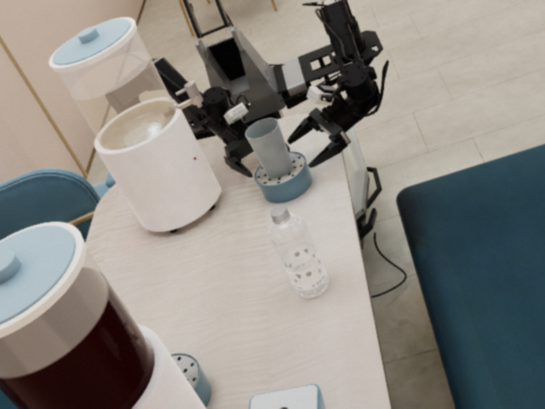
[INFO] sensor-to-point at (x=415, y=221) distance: 1.83 m.
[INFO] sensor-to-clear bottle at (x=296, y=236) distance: 1.20 m.
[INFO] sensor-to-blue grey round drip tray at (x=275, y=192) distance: 1.53 m.
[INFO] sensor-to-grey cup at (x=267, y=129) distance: 1.54 m.
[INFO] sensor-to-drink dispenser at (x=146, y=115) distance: 1.45 m.
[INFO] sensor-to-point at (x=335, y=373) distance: 1.13 m.
